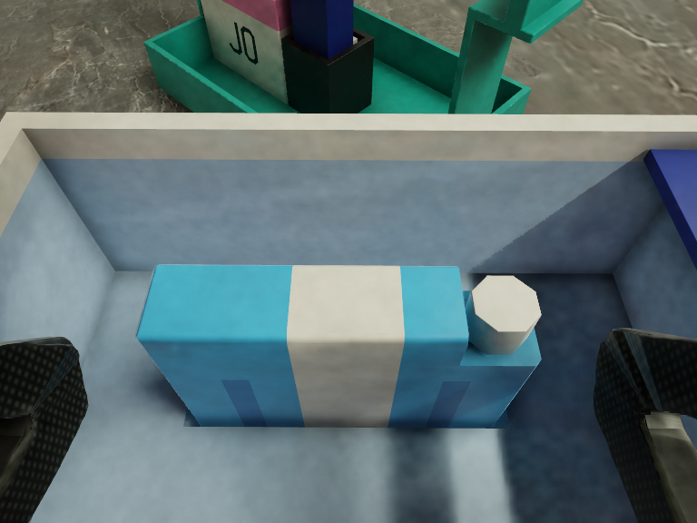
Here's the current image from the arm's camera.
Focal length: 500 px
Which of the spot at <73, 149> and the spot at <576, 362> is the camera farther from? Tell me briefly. Looks like the spot at <576, 362>.
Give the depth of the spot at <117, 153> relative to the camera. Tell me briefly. Around 11.9 cm.
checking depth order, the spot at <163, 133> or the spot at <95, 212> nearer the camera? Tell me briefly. It looks like the spot at <163, 133> is nearer.
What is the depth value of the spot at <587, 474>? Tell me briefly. Somewhere near 12.3 cm.
